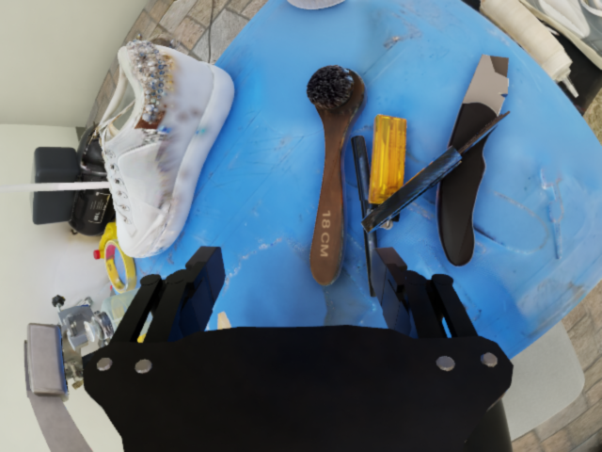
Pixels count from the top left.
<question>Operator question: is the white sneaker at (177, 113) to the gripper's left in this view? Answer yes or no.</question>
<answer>Yes</answer>
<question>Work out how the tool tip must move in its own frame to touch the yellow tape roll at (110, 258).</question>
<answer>13.4 inches left, 5.3 inches down, 9.7 inches forward</answer>
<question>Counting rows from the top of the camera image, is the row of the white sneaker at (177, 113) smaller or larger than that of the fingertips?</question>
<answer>Smaller</answer>
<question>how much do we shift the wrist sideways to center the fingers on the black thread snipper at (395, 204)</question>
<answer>2.3 inches right</answer>
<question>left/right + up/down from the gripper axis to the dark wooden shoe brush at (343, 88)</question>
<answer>1.3 inches right, 3.4 inches up</answer>
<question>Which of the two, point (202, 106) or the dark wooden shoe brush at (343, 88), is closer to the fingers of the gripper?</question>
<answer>The dark wooden shoe brush</answer>
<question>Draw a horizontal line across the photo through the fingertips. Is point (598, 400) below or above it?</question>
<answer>Below</answer>
